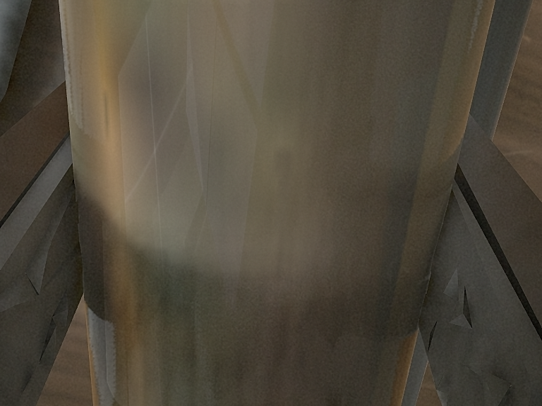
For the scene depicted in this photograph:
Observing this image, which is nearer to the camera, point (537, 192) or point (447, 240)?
point (447, 240)

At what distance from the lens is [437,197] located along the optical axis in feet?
0.15

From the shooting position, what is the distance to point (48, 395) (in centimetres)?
21.0

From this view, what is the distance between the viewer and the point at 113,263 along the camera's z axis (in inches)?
1.84

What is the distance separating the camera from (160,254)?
43 mm

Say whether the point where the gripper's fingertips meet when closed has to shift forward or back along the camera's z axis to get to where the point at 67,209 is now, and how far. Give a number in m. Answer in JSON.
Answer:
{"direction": "back", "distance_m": 0.020}

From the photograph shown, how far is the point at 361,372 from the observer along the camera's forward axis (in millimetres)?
50

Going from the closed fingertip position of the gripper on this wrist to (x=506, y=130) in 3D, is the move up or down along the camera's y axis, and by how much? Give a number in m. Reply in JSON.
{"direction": "up", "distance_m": 0.023}

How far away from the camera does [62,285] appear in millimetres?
50

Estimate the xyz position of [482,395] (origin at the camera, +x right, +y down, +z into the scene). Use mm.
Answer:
(15, 13, 40)

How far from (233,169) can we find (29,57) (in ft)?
0.53

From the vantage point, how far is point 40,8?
0.17m

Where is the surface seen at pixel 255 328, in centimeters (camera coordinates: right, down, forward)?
(-0.1, 1.0, 4.4)

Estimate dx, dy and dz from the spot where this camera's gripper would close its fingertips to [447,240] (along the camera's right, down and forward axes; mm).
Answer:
(16, 8, -20)

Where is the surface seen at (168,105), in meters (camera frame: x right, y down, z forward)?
(-0.007, -0.006, 0.038)

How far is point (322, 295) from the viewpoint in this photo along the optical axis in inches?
1.72

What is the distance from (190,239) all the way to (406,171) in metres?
0.02

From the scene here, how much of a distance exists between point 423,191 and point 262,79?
1.6cm

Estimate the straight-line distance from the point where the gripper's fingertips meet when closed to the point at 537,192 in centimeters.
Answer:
20.0

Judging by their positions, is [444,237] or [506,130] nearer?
[444,237]

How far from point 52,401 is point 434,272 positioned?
196 millimetres

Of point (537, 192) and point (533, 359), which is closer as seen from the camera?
point (533, 359)

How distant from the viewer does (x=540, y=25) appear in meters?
0.22

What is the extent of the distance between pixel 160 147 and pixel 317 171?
1.1cm

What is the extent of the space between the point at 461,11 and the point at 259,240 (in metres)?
0.02
